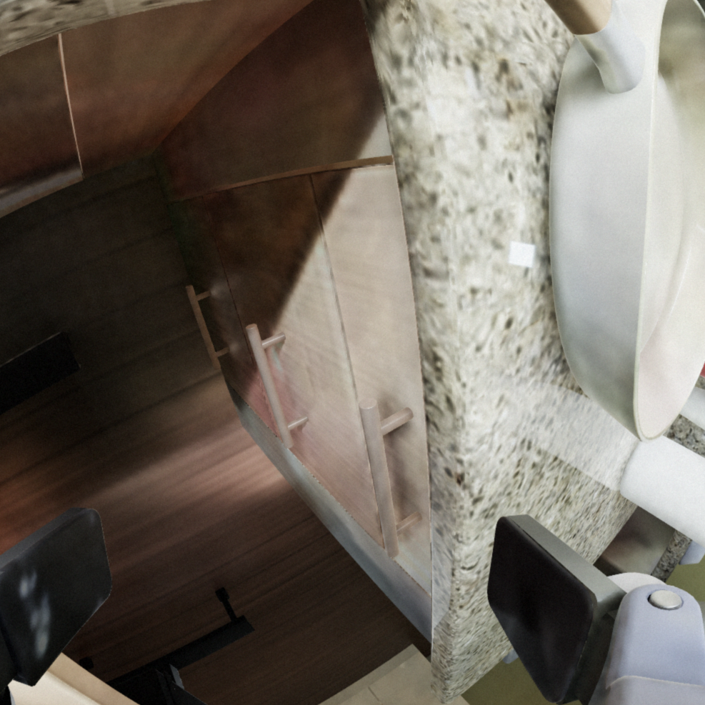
For the TCP to aim directly at the cream pan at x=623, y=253, the required in-plane correction is 0.12 meters to the right and 0.08 meters up.
I need to move sideways to line up with the surface at x=426, y=18, and the move is 0.04 meters to the right.
Taken left-right from the claw, the surface at x=404, y=493 is located 0.08 meters to the right.
In the end effector frame, the vertical misalignment between the approach axis and the surface at x=428, y=583 is 0.18 meters down.
